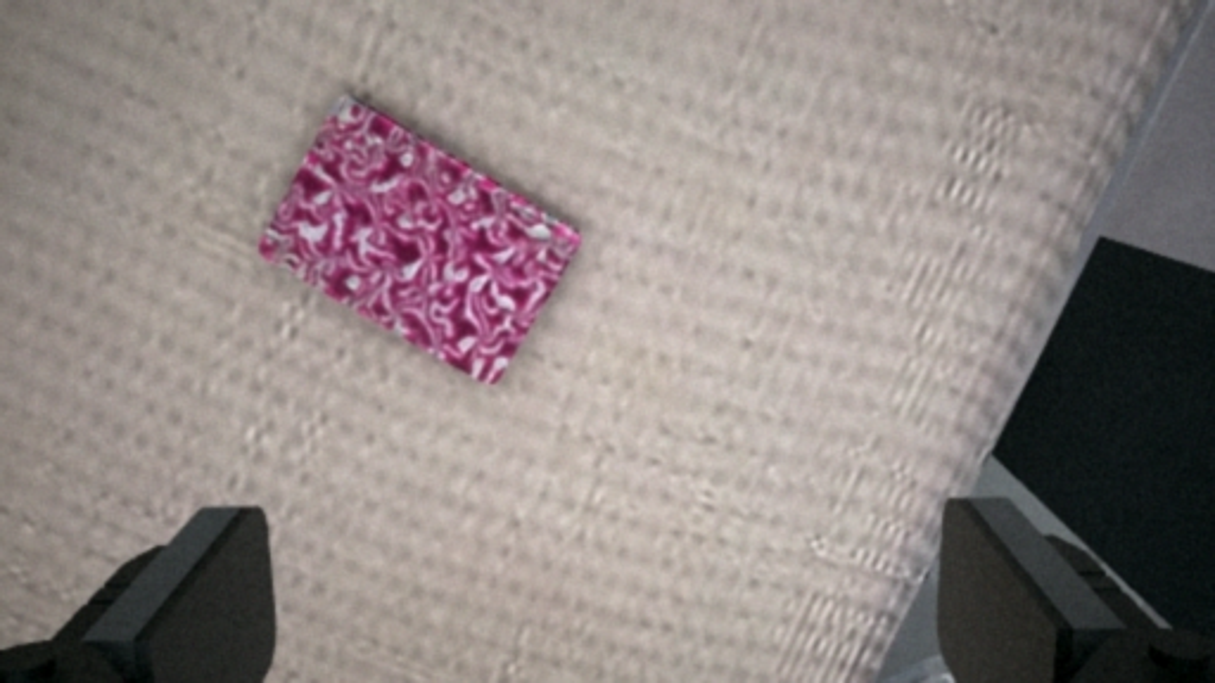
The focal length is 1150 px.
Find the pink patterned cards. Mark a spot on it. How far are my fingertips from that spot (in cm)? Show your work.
Where the fingertips would meet: pixel (605, 552), depth: about 15.2 cm
Pink patterned cards: pixel (402, 259), depth: about 36.6 cm
Forward = object depth - fingertip depth = 36.6 - 15.2 = 21.4 cm
Right of the fingertips: about -6.5 cm
Down from the fingertips: about -5.4 cm
Distance = sqrt(forward^2 + right^2 + down^2) = sqrt(21.4^2 + (-6.5)^2 + (-5.4)^2) = 23.0 cm
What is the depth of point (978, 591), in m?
0.131
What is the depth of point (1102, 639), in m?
0.108
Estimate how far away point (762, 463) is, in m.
0.389
